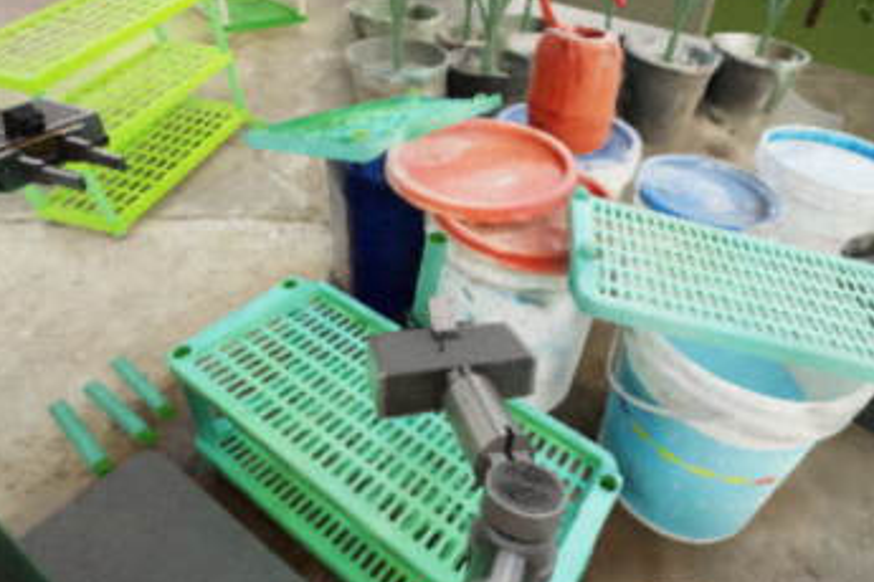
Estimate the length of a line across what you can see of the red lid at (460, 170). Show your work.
True span ≈ 30.4 cm
Edge pixels: (385, 170), (576, 170)
Apparent span = 576 - 385 = 191 px
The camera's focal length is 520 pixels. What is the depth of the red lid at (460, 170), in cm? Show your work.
Distance from the camera = focal length * true span / apparent span = 520 * 30.4 / 191 = 82.8 cm
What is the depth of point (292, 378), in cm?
67.5
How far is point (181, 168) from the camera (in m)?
1.329
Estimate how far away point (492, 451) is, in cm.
38.0
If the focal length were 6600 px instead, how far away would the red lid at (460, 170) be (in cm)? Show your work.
Distance from the camera = focal length * true span / apparent span = 6600 * 30.4 / 191 = 1050.5 cm
